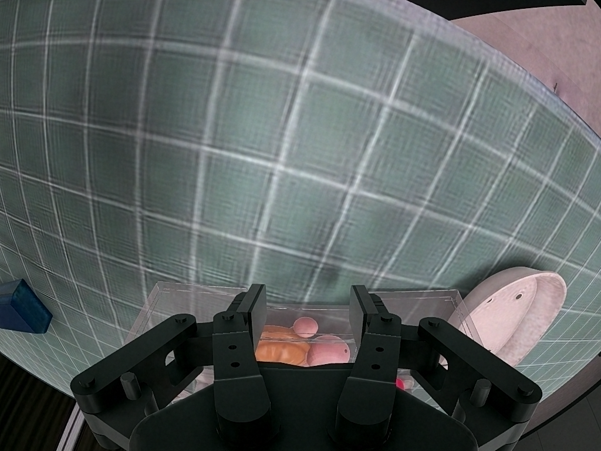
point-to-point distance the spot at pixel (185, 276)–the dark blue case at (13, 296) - 222 mm.
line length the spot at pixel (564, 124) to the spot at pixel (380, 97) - 119 mm.
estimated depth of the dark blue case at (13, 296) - 189 mm.
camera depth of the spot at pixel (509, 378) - 61 mm.
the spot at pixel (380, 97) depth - 119 mm.
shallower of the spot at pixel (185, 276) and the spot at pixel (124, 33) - The spot at pixel (124, 33).
